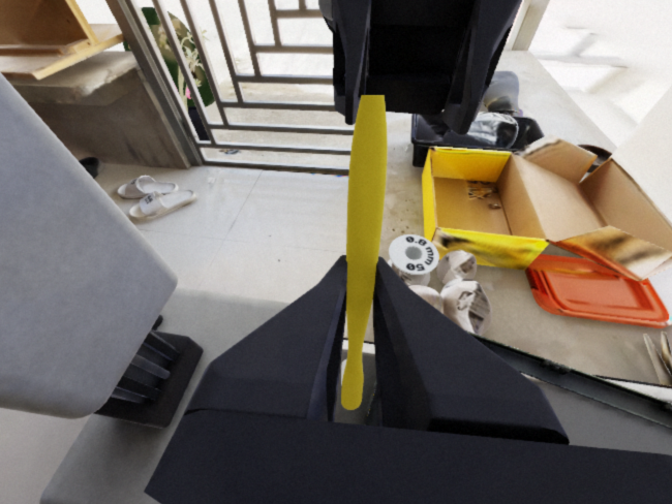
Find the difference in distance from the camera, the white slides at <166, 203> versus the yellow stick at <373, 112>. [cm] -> About 112.9 centimetres.
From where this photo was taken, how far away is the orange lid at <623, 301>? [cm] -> About 30.7 centimetres.
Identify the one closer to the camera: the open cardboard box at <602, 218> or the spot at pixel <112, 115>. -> The open cardboard box at <602, 218>.
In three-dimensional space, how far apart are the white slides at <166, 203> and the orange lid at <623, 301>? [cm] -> About 143.5 centimetres.
